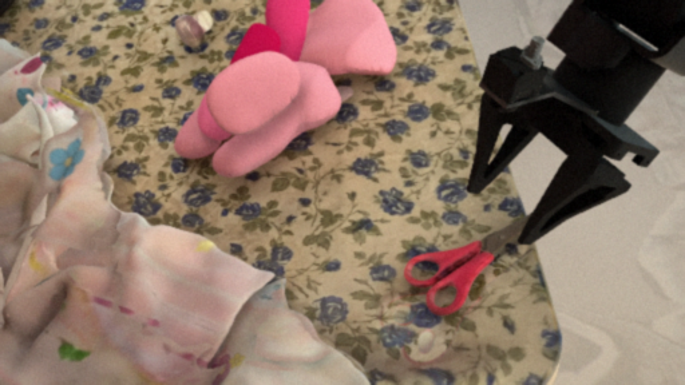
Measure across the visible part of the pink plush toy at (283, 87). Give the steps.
True span ≈ 10.7 cm
Edge pixels: (243, 36), (315, 128)
Span in the image = sqrt((315 - 243)^2 + (128 - 36)^2) = 117 px
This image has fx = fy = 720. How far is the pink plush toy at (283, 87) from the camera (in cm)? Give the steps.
Distance from the camera = focal length * true span / span in the image = 720 * 10.7 / 117 = 65.8 cm
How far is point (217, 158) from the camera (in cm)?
60.5
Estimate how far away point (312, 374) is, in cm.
48.7
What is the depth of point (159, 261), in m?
0.56
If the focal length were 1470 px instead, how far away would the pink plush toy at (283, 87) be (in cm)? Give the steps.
Distance from the camera = focal length * true span / span in the image = 1470 * 10.7 / 117 = 134.4 cm
